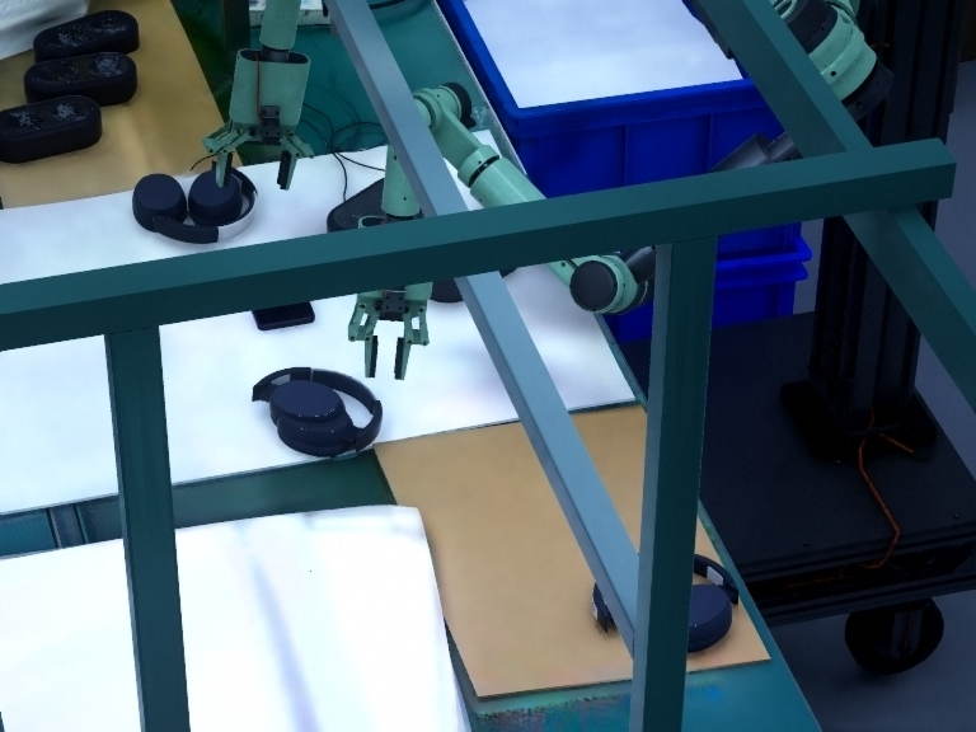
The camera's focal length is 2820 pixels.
Width of the dark headphones at x=324, y=435 please.
Answer: approximately 0.14m
